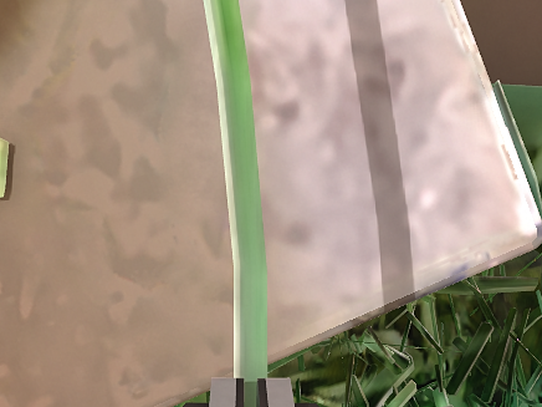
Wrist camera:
Can you tell me whether the stray green onion leaf at pixel (x=250, y=279) or the spot at pixel (x=520, y=203) is closer to the camera?
the stray green onion leaf at pixel (x=250, y=279)
Judge whether the spot at pixel (x=364, y=138) lies more than 100 mm away from the camera. Yes or no?
yes
From this vantage point, how far off is the spot at pixel (x=384, y=52) in millimetres?
255 mm
Determine whether the spot at pixel (x=167, y=120) or the spot at pixel (x=446, y=332) is closer to the camera.
the spot at pixel (x=167, y=120)
How far does the spot at pixel (x=427, y=110) lie from the point of view of this shot in millimetres?
258 mm
Tell me the distance from the viewpoint to the spot at pixel (x=54, y=161). Measure in millimetres.
246 mm
